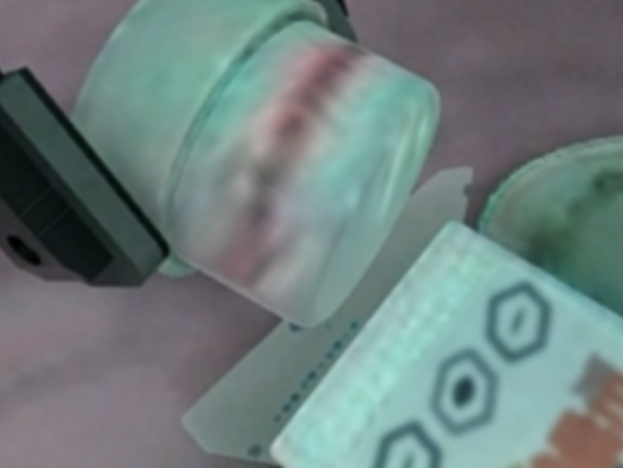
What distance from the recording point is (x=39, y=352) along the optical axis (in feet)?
0.798

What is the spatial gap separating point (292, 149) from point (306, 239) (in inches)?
0.55

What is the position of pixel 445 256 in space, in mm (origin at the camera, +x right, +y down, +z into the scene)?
(33, 5, 211)

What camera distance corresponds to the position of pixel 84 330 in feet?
0.802

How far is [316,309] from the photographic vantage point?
5.72 inches

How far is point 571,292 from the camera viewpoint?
0.197m

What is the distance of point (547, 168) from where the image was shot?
0.241 metres

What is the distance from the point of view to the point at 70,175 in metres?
0.131

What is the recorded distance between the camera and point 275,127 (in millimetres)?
133

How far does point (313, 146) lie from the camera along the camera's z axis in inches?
5.19

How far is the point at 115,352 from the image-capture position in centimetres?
23.9

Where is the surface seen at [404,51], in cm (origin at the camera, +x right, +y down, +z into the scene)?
(3.3, -6.3, 29.5)

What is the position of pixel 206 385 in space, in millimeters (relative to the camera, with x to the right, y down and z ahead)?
(-25, 38, 227)

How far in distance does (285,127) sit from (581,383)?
0.312ft
